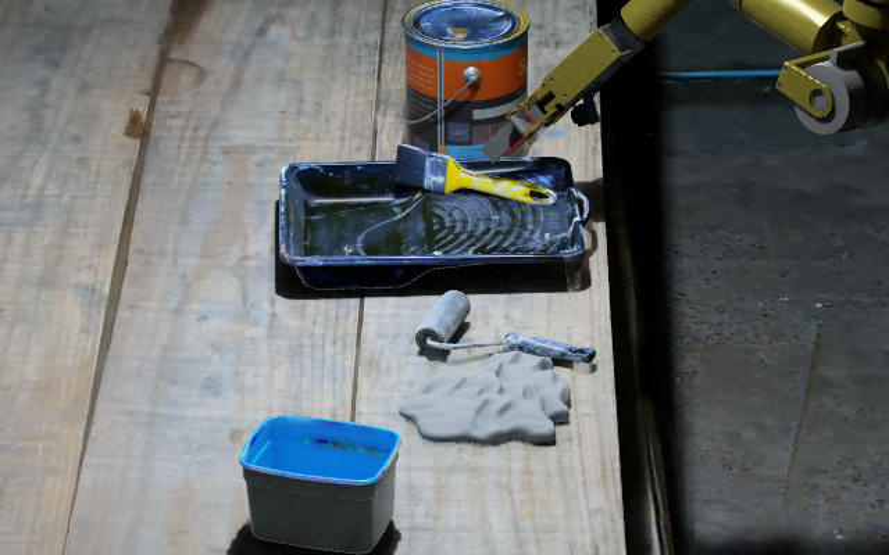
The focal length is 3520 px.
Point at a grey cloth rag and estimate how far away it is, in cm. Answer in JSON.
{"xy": [499, 405], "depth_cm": 366.6}
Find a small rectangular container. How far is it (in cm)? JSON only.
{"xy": [346, 486], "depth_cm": 341.2}
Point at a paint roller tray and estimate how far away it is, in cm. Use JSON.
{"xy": [335, 236], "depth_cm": 407.1}
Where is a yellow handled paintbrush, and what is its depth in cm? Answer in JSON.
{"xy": [428, 174], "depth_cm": 410.9}
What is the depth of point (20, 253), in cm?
404.5
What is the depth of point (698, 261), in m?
5.47
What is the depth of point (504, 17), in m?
4.22
